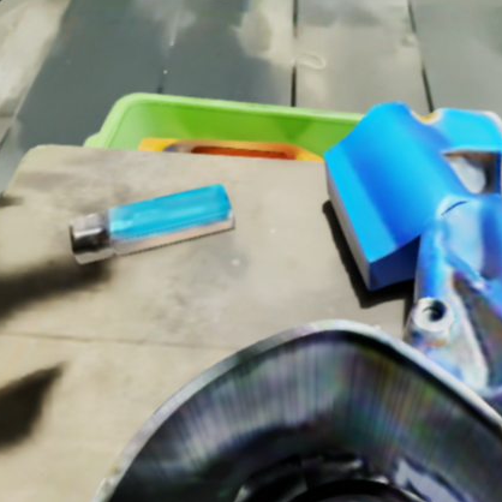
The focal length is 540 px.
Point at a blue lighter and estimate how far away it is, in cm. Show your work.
Pixel: (183, 217)
Opposite edges: (71, 241), (230, 205)
Apparent size = sqrt((230 - 71)^2 + (241 - 205)^2) = 163 px
Actual size ≈ 7.6 cm
Distance = focal length * actual size / apparent size = 540 * 7.6 / 163 = 25.2 cm
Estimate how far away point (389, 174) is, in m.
0.22
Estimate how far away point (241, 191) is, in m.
0.29
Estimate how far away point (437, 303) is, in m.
0.16
